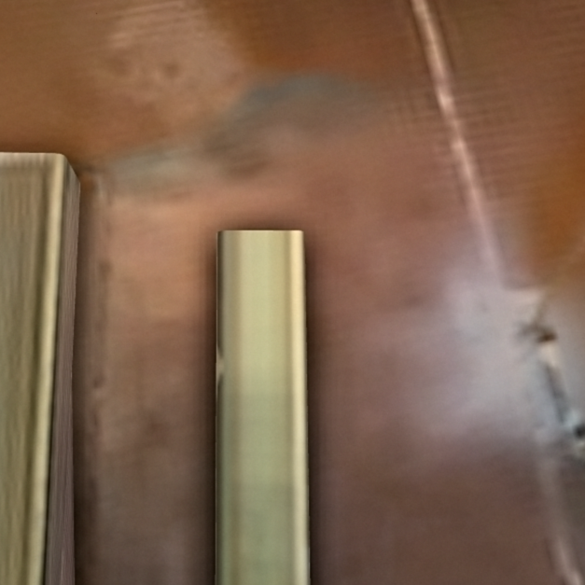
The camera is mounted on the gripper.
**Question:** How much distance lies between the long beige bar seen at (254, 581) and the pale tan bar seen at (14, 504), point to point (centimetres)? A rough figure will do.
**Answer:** 3 cm

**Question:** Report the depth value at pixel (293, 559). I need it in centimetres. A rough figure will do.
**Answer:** 11 cm

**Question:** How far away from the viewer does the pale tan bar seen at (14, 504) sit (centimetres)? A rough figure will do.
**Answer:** 10 cm

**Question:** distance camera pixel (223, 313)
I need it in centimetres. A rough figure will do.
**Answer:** 11 cm

